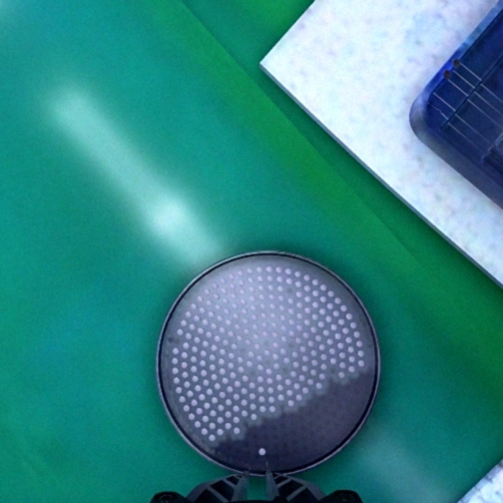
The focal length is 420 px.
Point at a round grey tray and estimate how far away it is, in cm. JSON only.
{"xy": [220, 378], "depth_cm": 18.9}
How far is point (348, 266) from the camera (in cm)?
19.7
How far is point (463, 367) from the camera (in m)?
0.20
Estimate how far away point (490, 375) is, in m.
0.20
